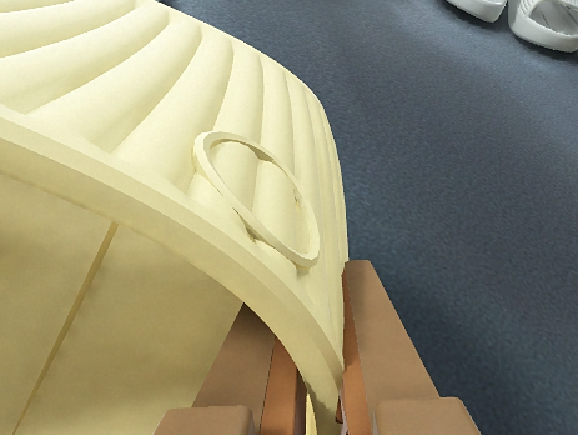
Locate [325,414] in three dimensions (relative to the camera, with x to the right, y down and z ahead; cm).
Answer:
(0.4, 2.2, 4.1)

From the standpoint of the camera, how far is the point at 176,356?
0.078 metres

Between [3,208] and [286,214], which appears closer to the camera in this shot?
[286,214]

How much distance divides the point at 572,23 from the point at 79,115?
74.0 centimetres

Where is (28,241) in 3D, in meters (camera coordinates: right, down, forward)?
(-0.055, 0.005, 0.087)

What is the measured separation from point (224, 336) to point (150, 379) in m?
0.016

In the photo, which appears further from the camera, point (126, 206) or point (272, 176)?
point (272, 176)

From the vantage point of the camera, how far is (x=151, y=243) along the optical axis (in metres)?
0.093

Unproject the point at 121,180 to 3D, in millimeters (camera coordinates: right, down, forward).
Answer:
(-13, -3, 31)

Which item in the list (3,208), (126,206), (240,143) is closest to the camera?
(126,206)

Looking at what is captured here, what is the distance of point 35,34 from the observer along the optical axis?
50 mm

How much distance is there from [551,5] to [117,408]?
2.629 ft

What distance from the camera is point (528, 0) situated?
0.520 metres

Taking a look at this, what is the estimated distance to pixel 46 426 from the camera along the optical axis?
2.59 inches

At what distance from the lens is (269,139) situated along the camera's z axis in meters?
0.062

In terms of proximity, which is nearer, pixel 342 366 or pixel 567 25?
pixel 342 366

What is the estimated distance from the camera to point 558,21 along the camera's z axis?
0.566 m

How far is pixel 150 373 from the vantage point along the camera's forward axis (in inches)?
2.95

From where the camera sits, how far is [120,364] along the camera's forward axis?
0.075 meters

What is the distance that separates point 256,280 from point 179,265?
0.199ft

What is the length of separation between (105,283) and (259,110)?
5.0cm

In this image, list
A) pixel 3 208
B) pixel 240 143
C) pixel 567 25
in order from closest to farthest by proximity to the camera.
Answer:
1. pixel 240 143
2. pixel 3 208
3. pixel 567 25

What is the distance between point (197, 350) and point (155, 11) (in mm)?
68
